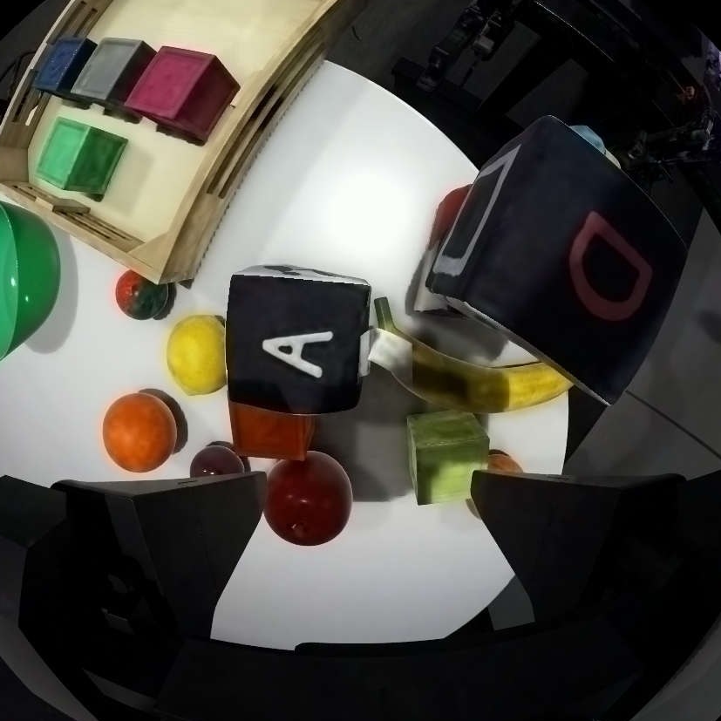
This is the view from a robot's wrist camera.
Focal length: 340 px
Input: Measure how far the mulberry pink block at column 163, row 94 and the yellow green block at column 439, row 458 are from each other.
Output: ~32.6cm.
Input: Less than 10cm from the camera: is that where the wooden tray at column 179, row 221 is? (yes/no)
Output: No.
Input: What's the range from the camera to pixel column 650, row 275?
Output: ~8.9cm.
Input: Calculate the distance from pixel column 471, row 411 to the wooden tray at column 179, row 221.
Output: ~24.5cm.
Input: I'd like to know the distance between pixel column 133, row 97 and pixel column 702, row 350.
Output: ~141.1cm.
Input: Estimate the extra distance from the camera to pixel column 702, row 350 compared with pixel column 24, row 474.
Output: ~39.4cm.
Input: In this picture, how far from the camera is pixel column 691, row 318?
Output: ~79.8cm.
